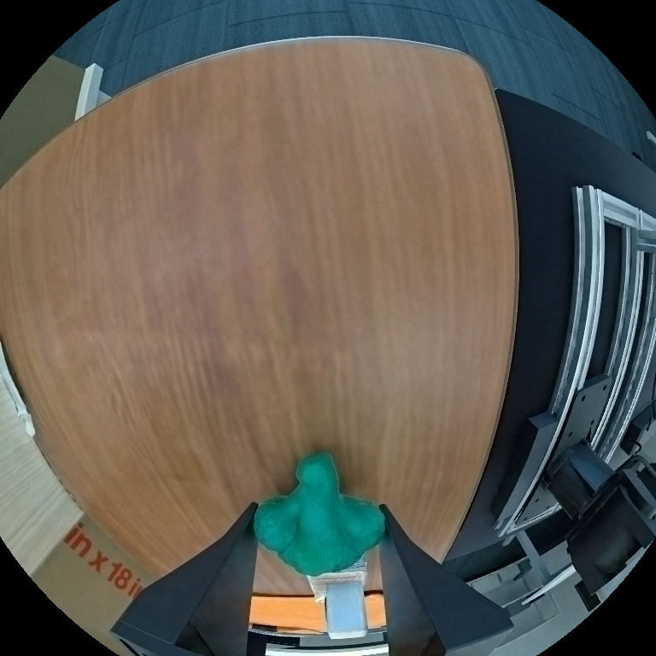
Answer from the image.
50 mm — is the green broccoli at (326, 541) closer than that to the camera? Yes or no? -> No
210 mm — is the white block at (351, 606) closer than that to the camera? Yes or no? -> Yes
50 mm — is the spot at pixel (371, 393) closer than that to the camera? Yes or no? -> No
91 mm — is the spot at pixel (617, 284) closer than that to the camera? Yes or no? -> No
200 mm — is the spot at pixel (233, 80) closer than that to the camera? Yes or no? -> Yes
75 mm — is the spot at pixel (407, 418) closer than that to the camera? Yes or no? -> No
